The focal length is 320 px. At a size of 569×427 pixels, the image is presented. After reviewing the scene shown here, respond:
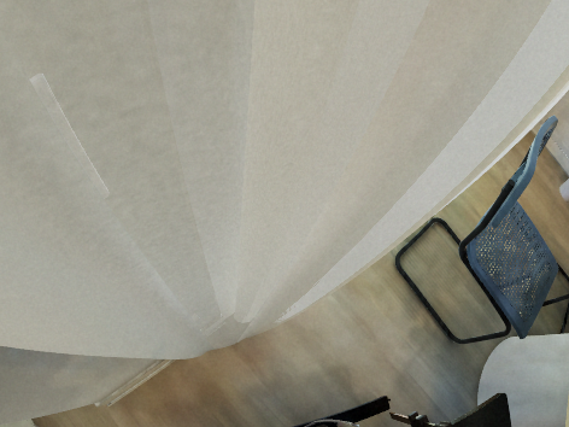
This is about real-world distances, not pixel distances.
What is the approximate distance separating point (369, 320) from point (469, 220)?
33.83 inches

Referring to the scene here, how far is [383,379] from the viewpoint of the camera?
1.227 metres

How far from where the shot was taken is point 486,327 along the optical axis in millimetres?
1387

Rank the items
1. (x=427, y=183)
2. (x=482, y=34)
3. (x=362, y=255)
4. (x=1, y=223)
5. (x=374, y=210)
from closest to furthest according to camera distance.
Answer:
(x=1, y=223)
(x=482, y=34)
(x=427, y=183)
(x=374, y=210)
(x=362, y=255)

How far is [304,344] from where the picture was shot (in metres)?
1.251

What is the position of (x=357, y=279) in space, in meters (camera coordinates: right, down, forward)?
(0.328, 0.290, 1.405)

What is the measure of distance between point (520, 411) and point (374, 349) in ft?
2.526

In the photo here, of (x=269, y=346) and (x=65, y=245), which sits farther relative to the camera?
(x=269, y=346)

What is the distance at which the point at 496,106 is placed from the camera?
83 millimetres

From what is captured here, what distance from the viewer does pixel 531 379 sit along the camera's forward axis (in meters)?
0.978

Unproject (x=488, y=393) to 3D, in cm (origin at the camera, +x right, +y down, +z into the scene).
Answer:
(99.4, 83.5, 116.8)

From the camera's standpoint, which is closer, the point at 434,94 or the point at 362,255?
the point at 434,94

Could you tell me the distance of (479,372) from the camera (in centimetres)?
128.3

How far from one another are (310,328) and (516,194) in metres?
0.924

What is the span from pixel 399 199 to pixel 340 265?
9.8 cm

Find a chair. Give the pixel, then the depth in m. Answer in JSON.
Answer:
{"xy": [509, 314], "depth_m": 0.942}

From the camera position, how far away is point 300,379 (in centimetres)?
118.7

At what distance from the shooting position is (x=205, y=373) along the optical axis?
114.2 cm
